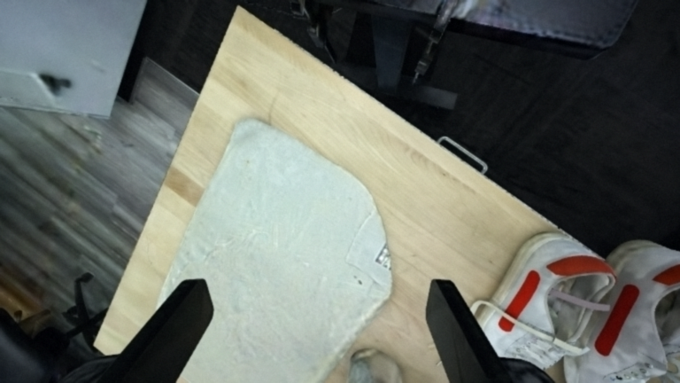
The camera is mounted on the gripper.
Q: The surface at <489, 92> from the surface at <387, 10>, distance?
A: 95.3 centimetres.
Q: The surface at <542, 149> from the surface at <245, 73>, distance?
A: 126.4 centimetres.
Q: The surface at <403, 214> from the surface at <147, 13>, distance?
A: 182.0 centimetres.
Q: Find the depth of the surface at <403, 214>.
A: 33.4 centimetres.
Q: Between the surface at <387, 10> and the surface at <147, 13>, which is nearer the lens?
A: The surface at <387, 10>.
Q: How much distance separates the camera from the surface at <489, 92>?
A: 101.3 centimetres.
